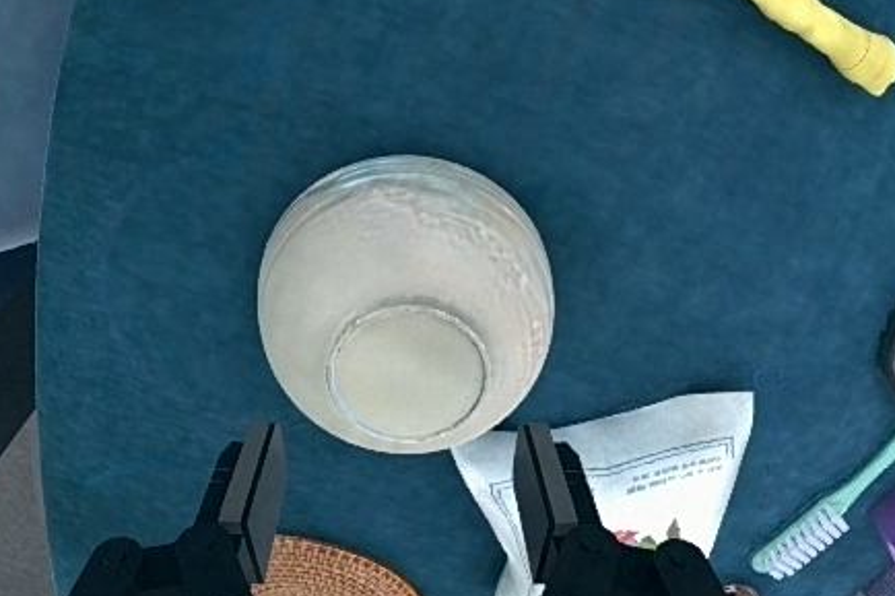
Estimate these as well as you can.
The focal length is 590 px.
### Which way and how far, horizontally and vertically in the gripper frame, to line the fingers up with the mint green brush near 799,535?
right: 9.8 inches / down: 6.1 inches

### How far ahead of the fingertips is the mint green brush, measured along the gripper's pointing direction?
approximately 3.1 inches

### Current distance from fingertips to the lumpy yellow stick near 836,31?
approximately 8.5 inches

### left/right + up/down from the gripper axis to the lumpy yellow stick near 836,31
right: 6.3 inches / up: 4.8 inches

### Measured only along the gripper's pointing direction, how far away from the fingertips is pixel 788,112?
approximately 3.6 inches

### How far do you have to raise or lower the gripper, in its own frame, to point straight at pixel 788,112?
up: 3.4 inches

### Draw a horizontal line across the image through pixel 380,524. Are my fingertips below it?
no

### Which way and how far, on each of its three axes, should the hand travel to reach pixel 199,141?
left: 2.9 inches / up: 2.6 inches / forward: 3.6 inches

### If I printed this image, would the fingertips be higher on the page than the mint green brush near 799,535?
yes

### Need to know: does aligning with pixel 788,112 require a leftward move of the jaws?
no

